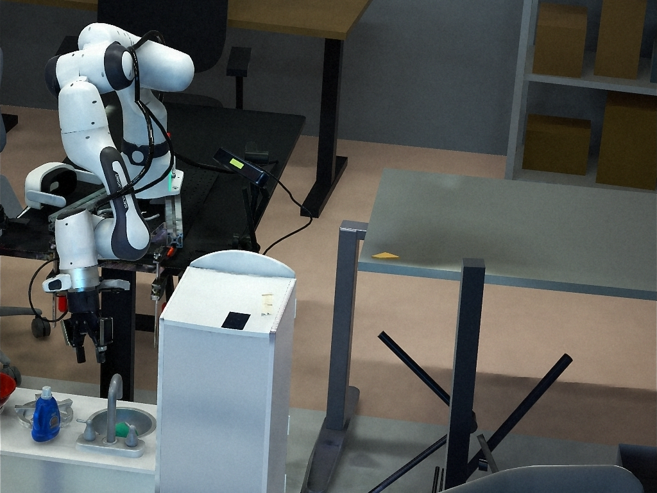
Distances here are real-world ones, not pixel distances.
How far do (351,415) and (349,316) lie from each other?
15.16 inches

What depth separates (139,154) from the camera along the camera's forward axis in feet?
14.639

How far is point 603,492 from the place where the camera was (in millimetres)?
2862

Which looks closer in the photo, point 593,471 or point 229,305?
point 593,471

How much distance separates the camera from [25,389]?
4.294 metres

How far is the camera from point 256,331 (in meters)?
3.802

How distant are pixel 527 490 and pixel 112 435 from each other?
1.451 metres

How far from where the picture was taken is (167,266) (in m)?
4.266

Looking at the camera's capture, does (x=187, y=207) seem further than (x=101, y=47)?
Yes

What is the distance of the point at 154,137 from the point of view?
4457 mm

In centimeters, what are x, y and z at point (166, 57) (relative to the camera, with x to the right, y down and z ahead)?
(-40.0, -46.7, 434.5)

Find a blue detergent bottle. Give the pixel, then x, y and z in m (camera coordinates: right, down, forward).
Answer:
(43, 426), at (-0.655, 0.413, 4.040)

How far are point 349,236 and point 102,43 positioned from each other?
0.941 meters

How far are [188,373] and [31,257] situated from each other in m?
0.652

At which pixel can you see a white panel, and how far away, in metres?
(251, 266), 4.075 metres

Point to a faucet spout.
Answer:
[116, 386]

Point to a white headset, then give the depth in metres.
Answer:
(49, 187), 4.509 metres

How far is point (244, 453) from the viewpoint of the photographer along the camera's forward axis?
3.927 meters

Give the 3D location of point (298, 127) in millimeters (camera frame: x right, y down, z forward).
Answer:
(-89, -356, 5258)

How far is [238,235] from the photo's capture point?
4325mm

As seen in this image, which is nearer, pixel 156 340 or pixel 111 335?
pixel 111 335
